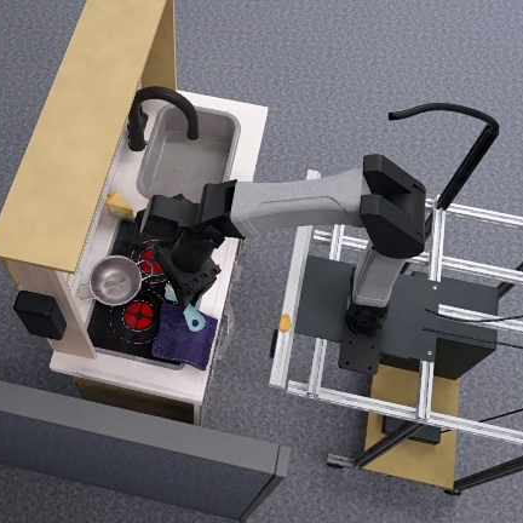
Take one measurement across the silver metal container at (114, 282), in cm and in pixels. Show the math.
True size ≈ 9.4 cm
Edges: (111, 304), (119, 255)
Apparent size = √((119 − 111)² + (304 − 255)²) = 50 px
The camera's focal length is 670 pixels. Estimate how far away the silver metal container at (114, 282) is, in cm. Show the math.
Distance from the camera = focal length × true size / apparent size = 670 × 9.4 / 50 = 126.0 cm
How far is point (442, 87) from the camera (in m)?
2.29
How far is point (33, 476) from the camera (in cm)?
173.2
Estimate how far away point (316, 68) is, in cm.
232.3
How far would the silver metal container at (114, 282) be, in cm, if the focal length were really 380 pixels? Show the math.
Distance from the camera = focal length × true size / apparent size = 380 × 9.4 / 50 = 71.4 cm
